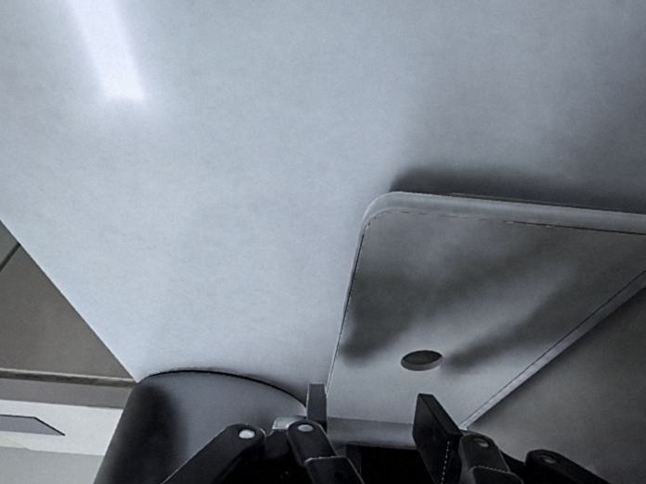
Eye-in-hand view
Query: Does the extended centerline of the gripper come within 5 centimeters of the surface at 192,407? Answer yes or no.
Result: No
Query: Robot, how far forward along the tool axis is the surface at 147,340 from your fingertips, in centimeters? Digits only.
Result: 6.2
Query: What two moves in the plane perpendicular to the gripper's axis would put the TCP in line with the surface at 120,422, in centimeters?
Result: left 15.8, down 5.0
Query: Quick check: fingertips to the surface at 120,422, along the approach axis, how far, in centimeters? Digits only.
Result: 8.1
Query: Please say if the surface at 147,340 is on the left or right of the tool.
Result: left
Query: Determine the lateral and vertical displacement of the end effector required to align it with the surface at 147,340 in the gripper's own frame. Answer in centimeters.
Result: left 12.6, up 1.4
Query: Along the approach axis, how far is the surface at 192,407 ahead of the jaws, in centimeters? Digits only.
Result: 6.5
